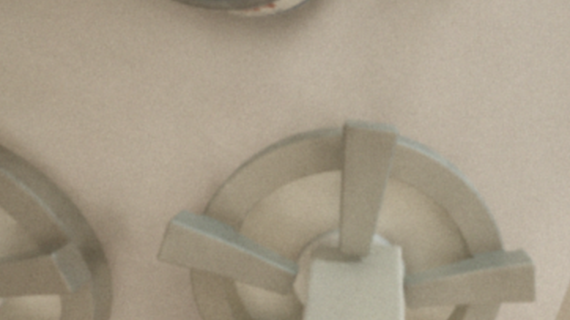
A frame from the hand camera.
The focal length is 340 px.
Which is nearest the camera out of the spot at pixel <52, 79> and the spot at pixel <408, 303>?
the spot at pixel <408, 303>
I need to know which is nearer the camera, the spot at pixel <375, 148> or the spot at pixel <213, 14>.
the spot at pixel <375, 148>
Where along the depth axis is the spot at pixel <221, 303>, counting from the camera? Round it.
15 cm
